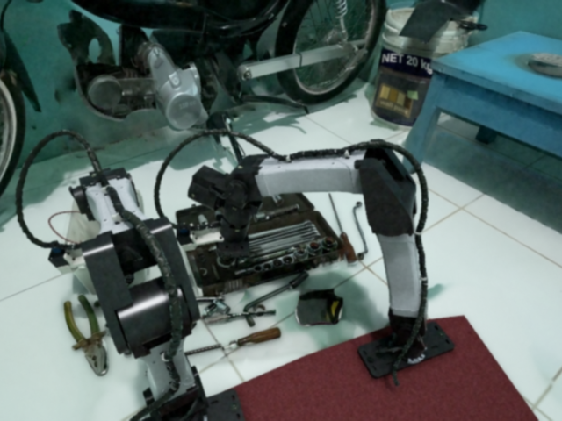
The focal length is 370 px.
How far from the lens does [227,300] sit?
0.892m

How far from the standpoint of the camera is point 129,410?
0.689 meters

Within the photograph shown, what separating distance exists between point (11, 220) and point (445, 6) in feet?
5.226

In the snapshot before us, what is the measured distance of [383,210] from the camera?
556 millimetres

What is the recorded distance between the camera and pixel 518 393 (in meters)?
0.747

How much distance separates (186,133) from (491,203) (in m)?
1.141

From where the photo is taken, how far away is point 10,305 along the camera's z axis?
33.56 inches

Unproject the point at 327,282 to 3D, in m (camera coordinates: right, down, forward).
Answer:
(0.115, 0.183, 0.946)

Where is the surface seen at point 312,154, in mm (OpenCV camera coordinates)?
(49, -88, 592)

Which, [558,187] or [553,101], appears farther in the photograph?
[558,187]

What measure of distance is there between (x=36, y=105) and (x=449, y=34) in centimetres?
139.1

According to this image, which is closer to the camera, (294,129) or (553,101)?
(553,101)

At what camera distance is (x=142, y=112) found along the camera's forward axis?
1466 millimetres

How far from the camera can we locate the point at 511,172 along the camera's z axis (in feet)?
4.508

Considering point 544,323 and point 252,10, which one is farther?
point 252,10

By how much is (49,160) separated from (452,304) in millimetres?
1386

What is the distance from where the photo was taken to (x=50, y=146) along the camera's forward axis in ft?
4.322
